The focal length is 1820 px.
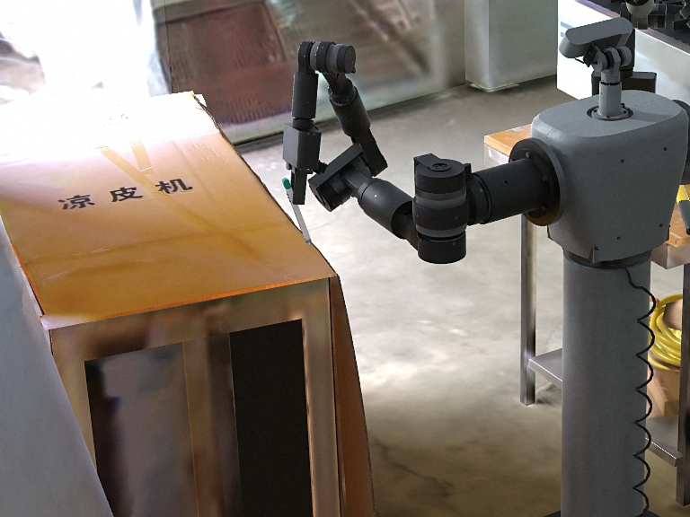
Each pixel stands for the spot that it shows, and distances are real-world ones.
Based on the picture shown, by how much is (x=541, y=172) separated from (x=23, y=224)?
43.18 inches

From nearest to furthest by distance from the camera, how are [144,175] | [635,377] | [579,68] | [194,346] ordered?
[194,346] < [635,377] < [144,175] < [579,68]

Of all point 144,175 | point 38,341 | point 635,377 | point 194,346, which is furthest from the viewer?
point 144,175

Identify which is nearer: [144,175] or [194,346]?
[194,346]

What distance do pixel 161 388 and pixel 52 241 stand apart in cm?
41.8

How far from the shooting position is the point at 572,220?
141.27 inches

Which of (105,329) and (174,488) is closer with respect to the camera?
(105,329)

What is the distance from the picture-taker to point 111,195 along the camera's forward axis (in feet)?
12.92

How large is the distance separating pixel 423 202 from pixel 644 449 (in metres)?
0.77

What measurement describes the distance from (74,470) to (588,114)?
122.6 centimetres

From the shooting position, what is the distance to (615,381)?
12.345ft

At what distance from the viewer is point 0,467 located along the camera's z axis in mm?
3040

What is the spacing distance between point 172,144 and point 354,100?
687mm

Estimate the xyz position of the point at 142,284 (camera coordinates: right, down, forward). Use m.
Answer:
(-0.392, 0.051, 3.528)

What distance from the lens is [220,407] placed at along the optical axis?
141.90 inches

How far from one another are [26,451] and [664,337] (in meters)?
2.03

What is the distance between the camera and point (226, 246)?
12.052ft

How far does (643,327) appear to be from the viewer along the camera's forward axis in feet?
12.30

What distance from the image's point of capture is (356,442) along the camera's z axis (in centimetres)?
384.4

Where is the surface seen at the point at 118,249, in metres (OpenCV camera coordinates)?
(-0.458, -0.017, 3.680)

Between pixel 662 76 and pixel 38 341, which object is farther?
pixel 662 76

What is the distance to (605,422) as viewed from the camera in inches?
149.78

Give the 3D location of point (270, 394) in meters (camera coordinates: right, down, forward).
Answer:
(-0.153, 0.280, 3.756)
